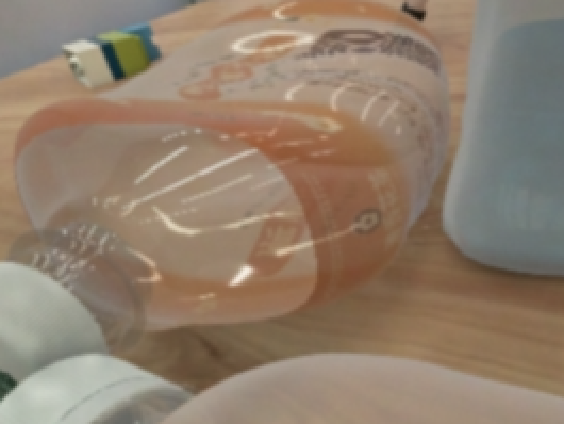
1. Seen from the camera, which is farther off, point column 141, row 1 or point column 411, row 235?
point column 141, row 1
2. Which of these two is further from the camera: point column 11, row 205, point column 56, row 69?
point column 56, row 69
3. What's the camera's distance to point column 190, row 344?
approx. 17.0 cm
4. So which is further, point column 28, row 344 or point column 152, row 56?
point column 152, row 56
5. What's the as-the-crow-flies distance from point column 152, row 56 to point column 28, row 344?
approx. 47.2 cm
